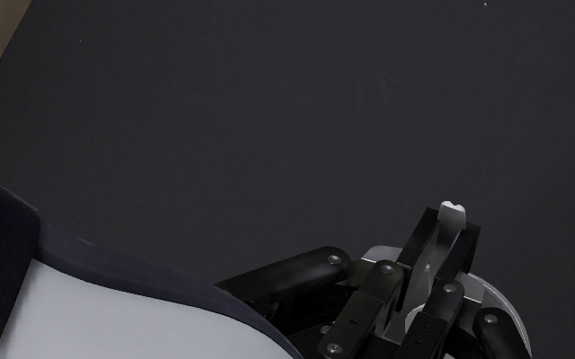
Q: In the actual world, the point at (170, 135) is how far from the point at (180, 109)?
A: 1.4 centimeters
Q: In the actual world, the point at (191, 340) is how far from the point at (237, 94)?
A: 58.8 centimeters
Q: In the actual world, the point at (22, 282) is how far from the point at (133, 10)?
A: 63.6 centimeters
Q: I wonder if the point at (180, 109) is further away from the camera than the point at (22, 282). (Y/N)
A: Y
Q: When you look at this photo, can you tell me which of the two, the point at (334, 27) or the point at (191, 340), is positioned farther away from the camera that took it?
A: The point at (334, 27)
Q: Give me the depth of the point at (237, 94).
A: 109.1 centimeters
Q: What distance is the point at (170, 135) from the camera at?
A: 108.5 centimeters
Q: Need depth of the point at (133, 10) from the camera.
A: 111.3 centimeters
